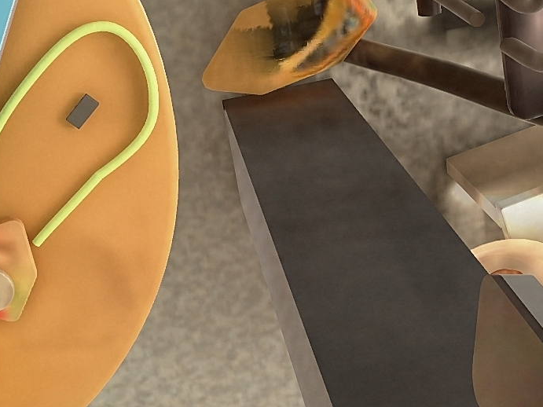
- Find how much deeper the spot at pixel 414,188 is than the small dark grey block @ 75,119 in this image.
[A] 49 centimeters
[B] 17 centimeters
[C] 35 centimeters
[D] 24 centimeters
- A
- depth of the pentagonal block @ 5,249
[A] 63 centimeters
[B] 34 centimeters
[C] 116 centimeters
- B
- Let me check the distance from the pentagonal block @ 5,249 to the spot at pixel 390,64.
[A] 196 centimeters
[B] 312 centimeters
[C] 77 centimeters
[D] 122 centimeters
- C
